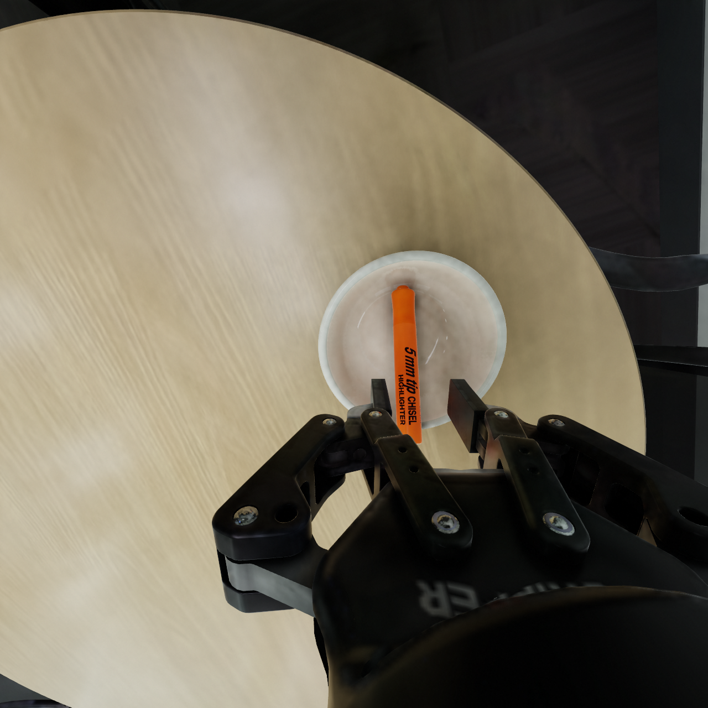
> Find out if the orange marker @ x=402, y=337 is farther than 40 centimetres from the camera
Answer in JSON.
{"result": false}
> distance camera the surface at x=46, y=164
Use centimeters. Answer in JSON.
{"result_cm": 23.6}
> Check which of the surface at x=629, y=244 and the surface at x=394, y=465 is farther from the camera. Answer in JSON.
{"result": "surface at x=629, y=244"}
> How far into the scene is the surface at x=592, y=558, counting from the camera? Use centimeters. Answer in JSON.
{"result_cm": 6.7}
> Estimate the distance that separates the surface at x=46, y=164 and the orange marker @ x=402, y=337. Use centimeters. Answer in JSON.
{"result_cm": 30.5}
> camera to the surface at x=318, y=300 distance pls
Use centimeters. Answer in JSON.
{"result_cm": 26.6}
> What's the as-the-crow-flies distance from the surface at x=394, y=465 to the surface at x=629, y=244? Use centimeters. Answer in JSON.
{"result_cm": 123.2}
